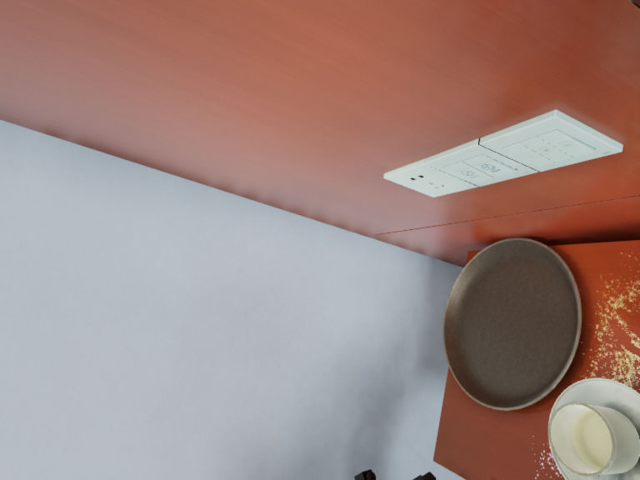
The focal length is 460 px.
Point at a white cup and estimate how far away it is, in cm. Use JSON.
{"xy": [605, 439], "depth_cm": 50.4}
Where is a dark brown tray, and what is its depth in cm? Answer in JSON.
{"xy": [528, 304], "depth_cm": 73.3}
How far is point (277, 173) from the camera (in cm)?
72.3
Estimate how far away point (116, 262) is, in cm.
82.8
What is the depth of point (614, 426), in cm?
47.7
